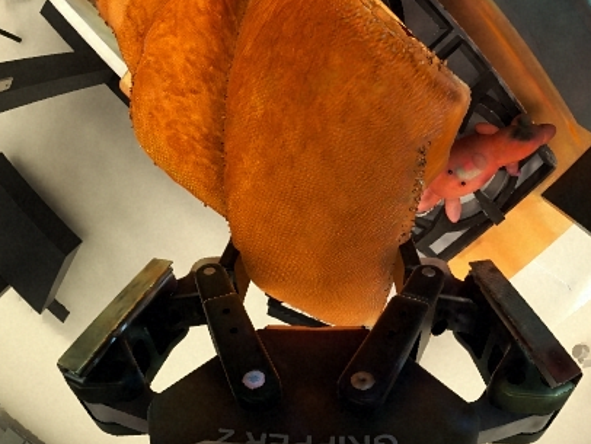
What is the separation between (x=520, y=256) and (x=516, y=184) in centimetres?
9.9

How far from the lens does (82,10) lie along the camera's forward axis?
0.900 ft

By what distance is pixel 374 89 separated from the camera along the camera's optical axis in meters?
0.086

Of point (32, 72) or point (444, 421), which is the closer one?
point (444, 421)

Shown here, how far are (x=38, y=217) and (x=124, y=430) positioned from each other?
1.164 m

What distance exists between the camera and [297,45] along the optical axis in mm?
94

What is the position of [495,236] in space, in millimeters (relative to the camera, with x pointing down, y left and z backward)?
(17, -183, -302)

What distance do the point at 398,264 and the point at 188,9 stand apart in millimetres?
133

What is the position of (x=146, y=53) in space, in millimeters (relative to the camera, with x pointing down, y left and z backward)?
(-64, 60, -125)

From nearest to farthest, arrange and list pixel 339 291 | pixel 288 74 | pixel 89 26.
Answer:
pixel 288 74 → pixel 339 291 → pixel 89 26

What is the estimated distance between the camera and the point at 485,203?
25.4cm

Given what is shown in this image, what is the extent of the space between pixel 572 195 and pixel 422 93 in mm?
250

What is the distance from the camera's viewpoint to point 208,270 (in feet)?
0.431

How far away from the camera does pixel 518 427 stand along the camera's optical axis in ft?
0.243

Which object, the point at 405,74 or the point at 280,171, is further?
the point at 280,171

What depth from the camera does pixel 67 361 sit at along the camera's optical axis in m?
0.084

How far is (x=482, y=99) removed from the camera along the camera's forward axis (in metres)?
0.225
